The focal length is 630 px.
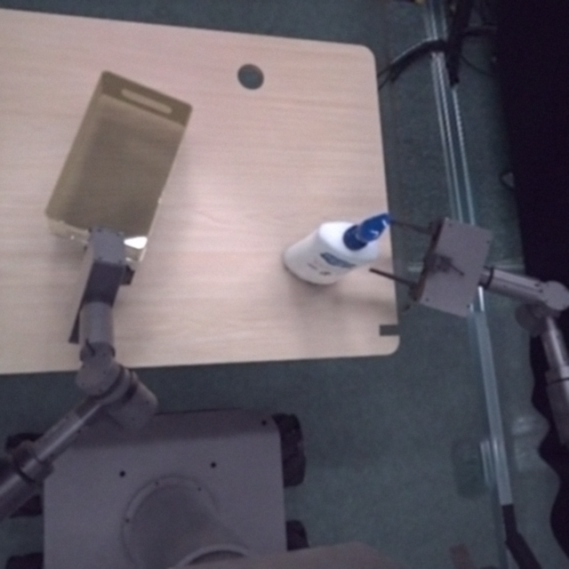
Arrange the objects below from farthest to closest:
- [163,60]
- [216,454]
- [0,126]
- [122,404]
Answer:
[216,454] > [163,60] > [0,126] > [122,404]

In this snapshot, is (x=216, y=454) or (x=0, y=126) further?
(x=216, y=454)

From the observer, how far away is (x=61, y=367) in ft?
3.209

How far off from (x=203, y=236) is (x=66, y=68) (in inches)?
14.22

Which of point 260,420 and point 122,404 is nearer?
point 122,404

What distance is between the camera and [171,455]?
132.1 centimetres

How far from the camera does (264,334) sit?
3.535 feet

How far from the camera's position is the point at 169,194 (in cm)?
107.2

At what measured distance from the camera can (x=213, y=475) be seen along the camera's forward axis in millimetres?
1338

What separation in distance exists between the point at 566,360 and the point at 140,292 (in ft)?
2.318

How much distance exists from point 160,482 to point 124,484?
0.073 m

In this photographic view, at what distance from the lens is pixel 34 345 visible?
0.972 metres

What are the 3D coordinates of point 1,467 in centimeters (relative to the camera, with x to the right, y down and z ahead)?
(-32.8, 21.2, 73.2)

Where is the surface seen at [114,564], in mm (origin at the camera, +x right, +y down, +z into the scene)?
(-339, 557, 1256)

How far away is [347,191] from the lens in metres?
1.167

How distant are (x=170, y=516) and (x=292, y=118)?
2.362ft

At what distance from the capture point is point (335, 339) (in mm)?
1112
